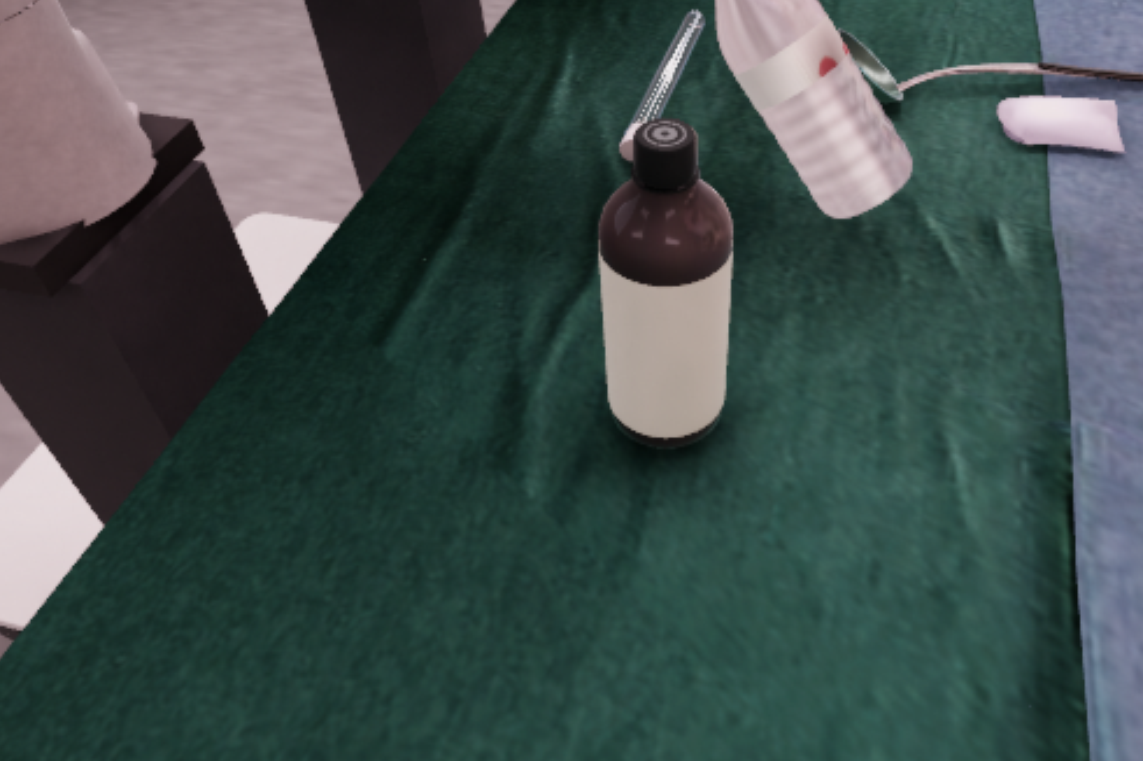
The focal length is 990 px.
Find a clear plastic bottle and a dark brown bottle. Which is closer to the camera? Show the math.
Clear plastic bottle: at (753, 33), depth: about 58.5 cm
Dark brown bottle: at (683, 396), depth: about 50.9 cm
Comparison: 50.9 < 58.5
Closer to the camera: dark brown bottle
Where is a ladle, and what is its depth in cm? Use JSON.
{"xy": [881, 77], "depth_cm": 81.7}
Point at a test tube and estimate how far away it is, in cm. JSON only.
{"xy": [664, 82], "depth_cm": 79.1}
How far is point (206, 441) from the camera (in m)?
0.553
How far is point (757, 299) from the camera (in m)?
0.631
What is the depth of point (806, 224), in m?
0.685
